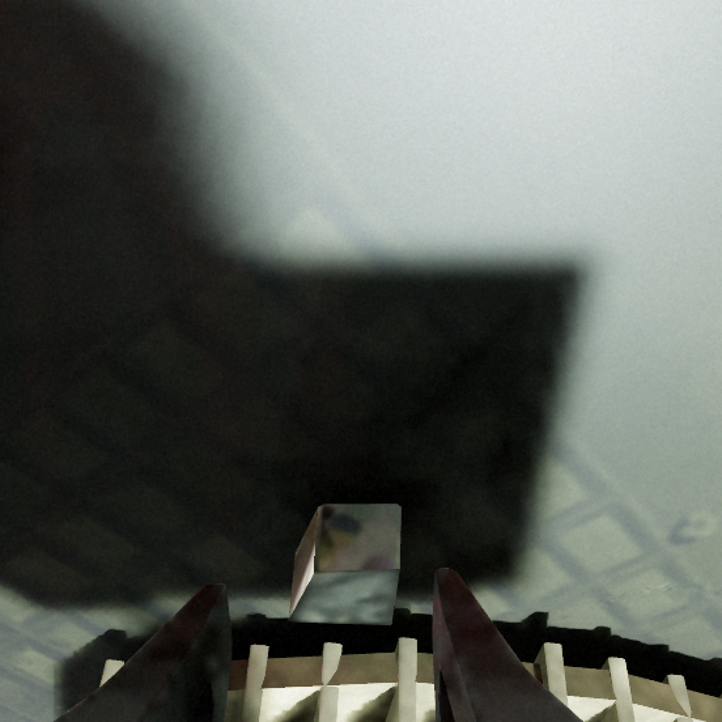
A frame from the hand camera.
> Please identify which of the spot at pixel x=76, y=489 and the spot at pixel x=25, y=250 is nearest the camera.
The closer one is the spot at pixel x=25, y=250.
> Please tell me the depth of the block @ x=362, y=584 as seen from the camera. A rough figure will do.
Roughly 13 cm from the viewpoint.
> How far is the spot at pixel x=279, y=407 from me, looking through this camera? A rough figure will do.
I'd say 13 cm.
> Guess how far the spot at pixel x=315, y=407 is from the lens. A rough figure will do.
Estimated at 13 cm.
